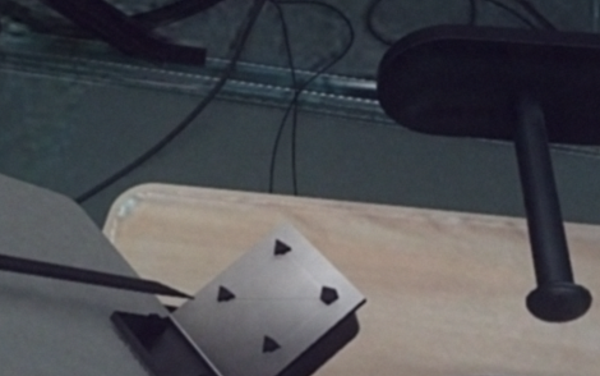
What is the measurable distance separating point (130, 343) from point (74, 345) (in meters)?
0.016

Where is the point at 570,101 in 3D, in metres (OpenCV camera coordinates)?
(0.044, -0.014, 0.142)

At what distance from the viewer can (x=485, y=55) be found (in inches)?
5.33

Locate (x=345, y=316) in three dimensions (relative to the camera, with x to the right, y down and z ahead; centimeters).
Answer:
(1.0, 2.7, 18.2)

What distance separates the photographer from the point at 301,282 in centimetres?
18.8

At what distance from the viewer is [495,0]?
1.469 meters

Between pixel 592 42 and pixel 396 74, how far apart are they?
1.18 inches

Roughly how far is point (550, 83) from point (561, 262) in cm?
3.3

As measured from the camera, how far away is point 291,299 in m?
0.186

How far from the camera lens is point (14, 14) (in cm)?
148.4

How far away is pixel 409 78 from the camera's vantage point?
140 millimetres

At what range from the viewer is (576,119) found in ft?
0.477

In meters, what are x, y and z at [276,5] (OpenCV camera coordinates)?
(-0.038, -0.296, 1.443)

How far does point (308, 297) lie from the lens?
0.609 feet

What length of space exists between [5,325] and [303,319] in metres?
0.062

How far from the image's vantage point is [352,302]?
18.3cm
